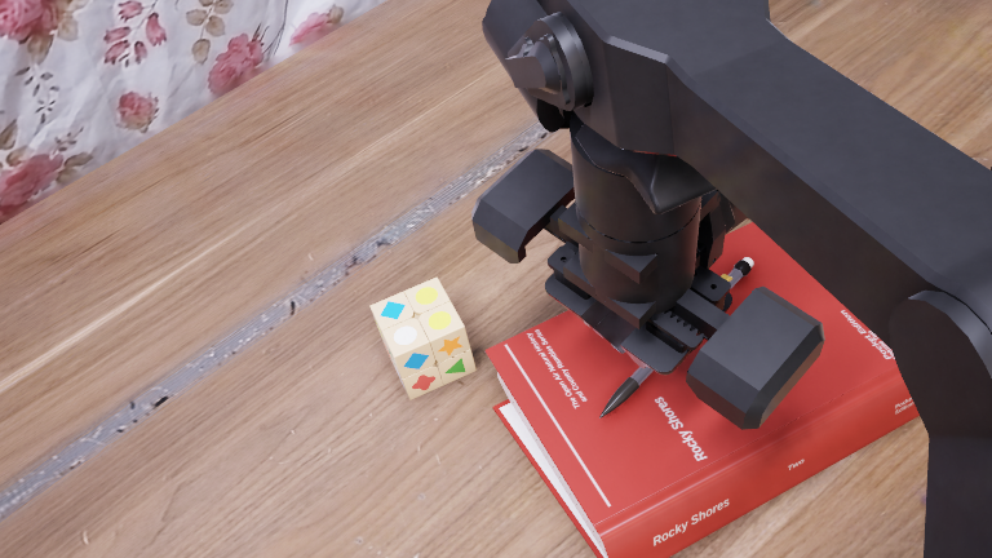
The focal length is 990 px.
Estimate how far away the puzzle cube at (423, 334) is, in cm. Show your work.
Real size: about 6.8 cm
Opposite edges: (404, 290), (445, 383)
Size in the image = sqrt((445 - 404)^2 + (383 - 290)^2) = 102 px
Distance = focal length * real size / size in the image = 990 * 6.8 / 102 = 66.0 cm
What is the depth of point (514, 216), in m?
0.52
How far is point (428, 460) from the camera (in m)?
0.63
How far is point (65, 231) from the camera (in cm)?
82.6
